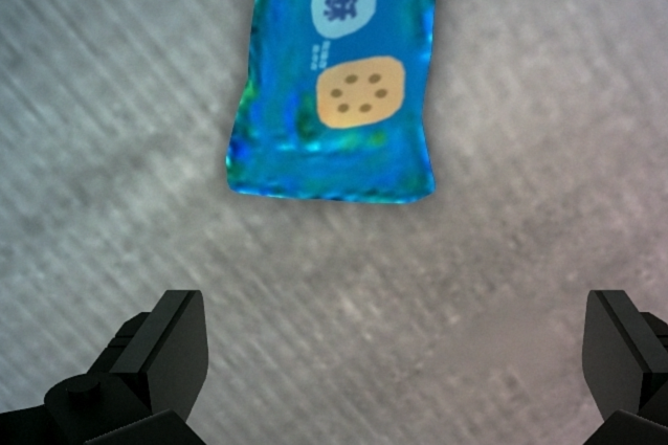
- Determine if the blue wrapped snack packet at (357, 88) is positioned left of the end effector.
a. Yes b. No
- a
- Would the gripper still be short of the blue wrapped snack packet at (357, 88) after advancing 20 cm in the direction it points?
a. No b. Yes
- a
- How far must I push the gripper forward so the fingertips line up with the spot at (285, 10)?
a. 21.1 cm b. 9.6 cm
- b
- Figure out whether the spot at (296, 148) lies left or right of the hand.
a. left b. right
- a
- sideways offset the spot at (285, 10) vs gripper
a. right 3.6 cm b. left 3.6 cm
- b
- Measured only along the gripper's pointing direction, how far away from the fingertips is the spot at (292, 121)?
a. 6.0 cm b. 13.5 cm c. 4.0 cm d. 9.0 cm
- d
